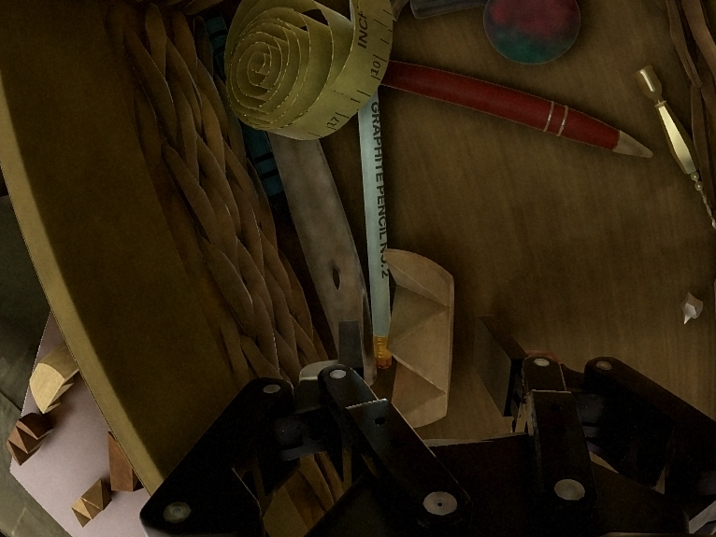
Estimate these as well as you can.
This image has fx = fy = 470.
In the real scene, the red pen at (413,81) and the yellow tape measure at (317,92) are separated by 0.036 m, point to point.
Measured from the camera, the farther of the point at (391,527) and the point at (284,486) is the point at (284,486).
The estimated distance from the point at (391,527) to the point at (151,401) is 0.068 m.
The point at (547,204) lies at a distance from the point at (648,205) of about 0.040 m.
